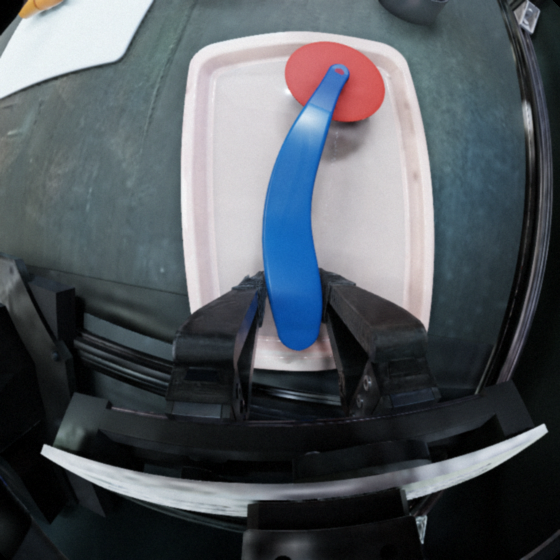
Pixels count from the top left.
Going by depth from the camera, is pixel (179, 347) the nearer one relative to the blue handled utensil at (322, 69)? Answer: Yes
is pixel (283, 170) closer than 0.2 metres to the camera Answer: Yes
Which of pixel (416, 549) and pixel (463, 375) is at the greater distance from the camera? Answer in a sentence. Answer: Pixel (463, 375) sits farther back.
Camera-to-pixel (299, 152) range (m)? Roughly is fine. Tell me briefly. Answer: Around 0.11 metres.
Find the depth of pixel (63, 278). Measure in m. Roughly is fine. Tell me briefly. Answer: Roughly 0.17 metres.
How far away does pixel (144, 471) sit from the point where this was shot (m)? Roughly is fine. Tell me briefly. Answer: Somewhere near 0.20 metres.
